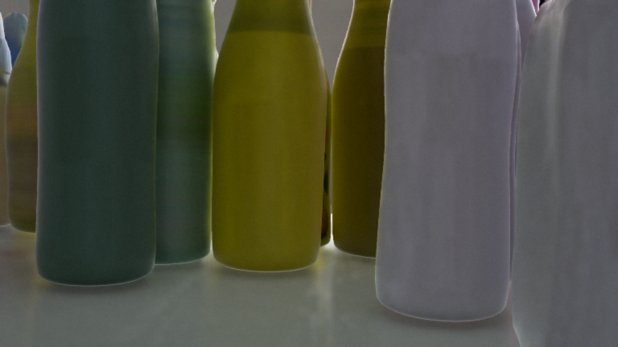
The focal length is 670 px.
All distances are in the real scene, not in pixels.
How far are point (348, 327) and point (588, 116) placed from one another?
0.149 m

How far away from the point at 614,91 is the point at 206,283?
242 mm

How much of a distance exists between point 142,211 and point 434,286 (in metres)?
0.150

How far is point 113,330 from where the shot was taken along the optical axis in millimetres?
262

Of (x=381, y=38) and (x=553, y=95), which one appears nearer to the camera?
(x=553, y=95)

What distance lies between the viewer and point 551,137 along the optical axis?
176mm

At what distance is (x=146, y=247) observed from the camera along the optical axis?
1.115 ft

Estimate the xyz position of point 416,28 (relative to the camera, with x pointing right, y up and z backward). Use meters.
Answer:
(0.045, 0.060, -0.277)

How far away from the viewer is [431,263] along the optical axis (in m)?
0.277

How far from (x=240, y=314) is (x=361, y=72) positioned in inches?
7.47

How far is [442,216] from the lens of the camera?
0.903 ft

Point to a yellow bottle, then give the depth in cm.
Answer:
(273,118), 36.2 cm

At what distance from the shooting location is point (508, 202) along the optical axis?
0.291 meters

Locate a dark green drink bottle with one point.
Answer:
(117, 87)

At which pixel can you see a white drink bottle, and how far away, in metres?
(426, 126), 0.277 metres

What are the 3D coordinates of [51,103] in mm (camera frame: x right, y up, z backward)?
(-124, 34, -320)

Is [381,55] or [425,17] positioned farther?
[381,55]

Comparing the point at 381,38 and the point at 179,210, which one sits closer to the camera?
the point at 179,210

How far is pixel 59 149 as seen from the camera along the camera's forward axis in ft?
1.048

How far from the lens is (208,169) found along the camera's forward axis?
0.399 m
